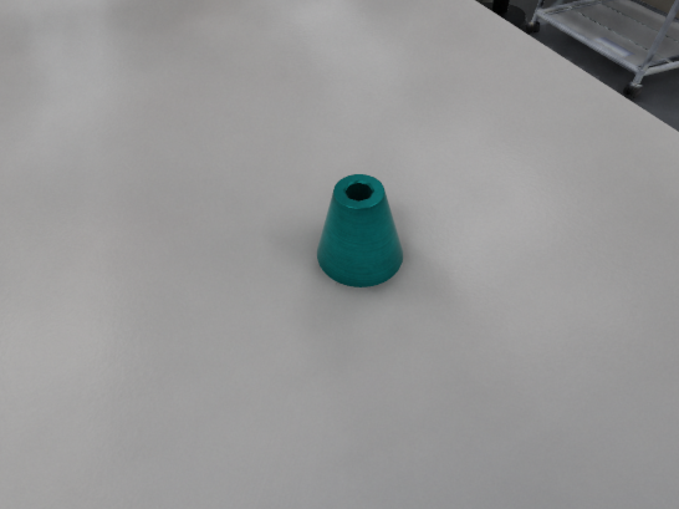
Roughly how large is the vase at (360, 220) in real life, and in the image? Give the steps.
Real span ≈ 6.2 cm
Endpoints: (360, 174), (360, 287)
Apparent span = 287 - 174 = 113 px
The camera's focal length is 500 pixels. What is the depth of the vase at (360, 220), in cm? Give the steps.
Depth = focal length × real span / apparent span = 500 × 6.2 / 113 = 27.4 cm
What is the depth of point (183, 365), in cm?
25.3
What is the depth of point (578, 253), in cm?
27.6
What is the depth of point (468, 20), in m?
0.492
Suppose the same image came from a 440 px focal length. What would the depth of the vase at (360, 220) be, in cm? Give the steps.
Depth = focal length × real span / apparent span = 440 × 6.2 / 113 = 24.1 cm
